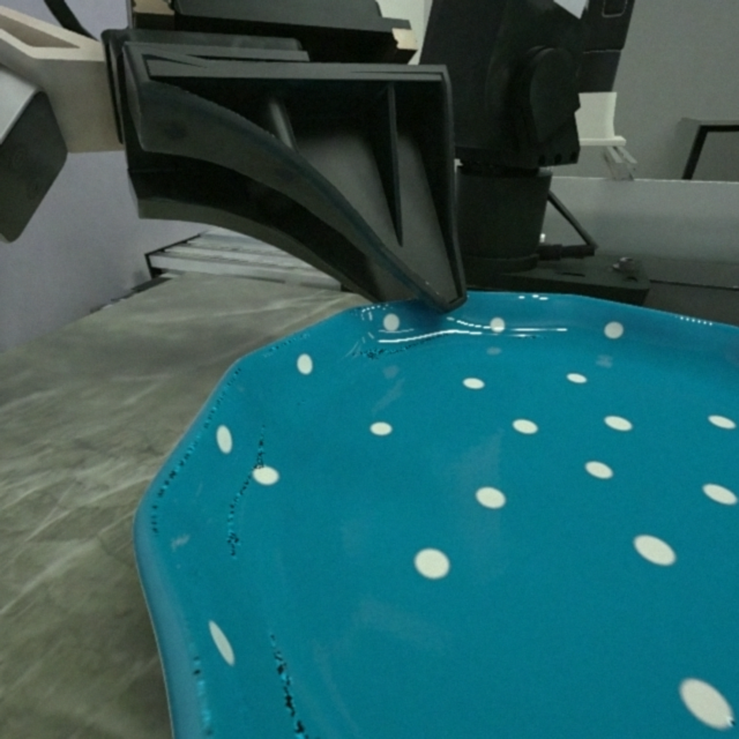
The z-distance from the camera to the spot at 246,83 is 116mm.
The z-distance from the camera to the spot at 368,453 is 114mm.
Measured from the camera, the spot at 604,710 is 63mm away.
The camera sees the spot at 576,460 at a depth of 112mm.
